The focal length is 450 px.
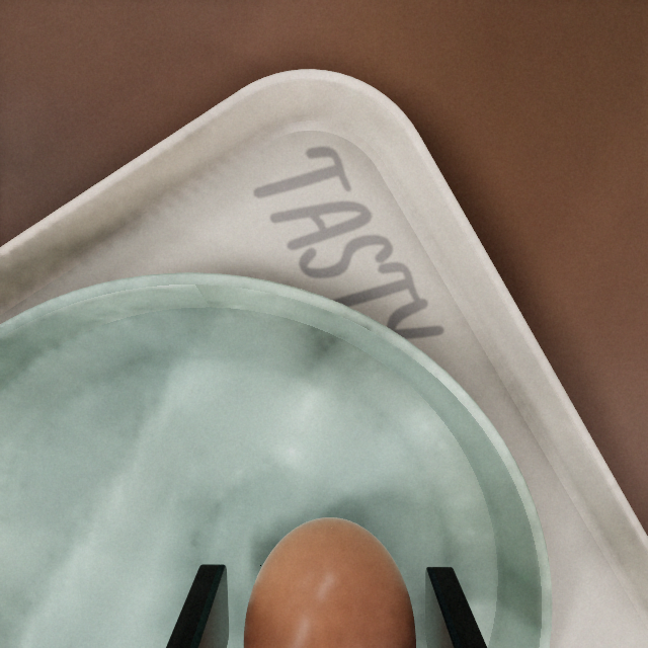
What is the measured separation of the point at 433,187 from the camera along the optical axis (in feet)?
0.363

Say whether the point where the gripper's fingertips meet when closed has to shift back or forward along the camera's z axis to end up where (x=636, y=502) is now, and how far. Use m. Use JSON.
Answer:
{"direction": "forward", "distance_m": 0.018}

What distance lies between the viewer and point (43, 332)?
0.113 metres

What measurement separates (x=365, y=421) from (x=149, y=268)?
0.076 m

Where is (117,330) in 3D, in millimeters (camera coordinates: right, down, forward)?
(-56, 2, 122)

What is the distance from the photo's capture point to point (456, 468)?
12.8 cm

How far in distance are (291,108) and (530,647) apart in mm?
156

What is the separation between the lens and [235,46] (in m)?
0.125

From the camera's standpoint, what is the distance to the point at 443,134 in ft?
0.422

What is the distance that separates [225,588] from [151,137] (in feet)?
0.413

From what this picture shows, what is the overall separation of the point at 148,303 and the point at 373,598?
0.088 meters

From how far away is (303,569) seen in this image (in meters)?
0.101

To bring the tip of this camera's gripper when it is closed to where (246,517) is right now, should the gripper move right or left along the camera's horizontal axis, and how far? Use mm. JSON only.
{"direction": "left", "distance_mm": 24}

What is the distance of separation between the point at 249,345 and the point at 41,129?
0.086m

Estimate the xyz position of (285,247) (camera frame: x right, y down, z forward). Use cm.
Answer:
(-1.1, -2.2, 12.6)

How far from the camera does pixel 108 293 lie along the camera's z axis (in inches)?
4.19

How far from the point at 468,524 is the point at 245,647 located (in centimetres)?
6.8

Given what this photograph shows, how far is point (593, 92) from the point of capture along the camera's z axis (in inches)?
5.02

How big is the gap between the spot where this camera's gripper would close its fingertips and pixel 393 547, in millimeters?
24

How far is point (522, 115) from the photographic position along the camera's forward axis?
12.8 cm

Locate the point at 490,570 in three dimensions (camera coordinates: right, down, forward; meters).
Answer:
(0.048, 0.072, 0.130)

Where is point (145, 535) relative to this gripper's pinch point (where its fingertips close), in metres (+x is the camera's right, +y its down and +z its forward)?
(-0.054, -0.011, 0.010)
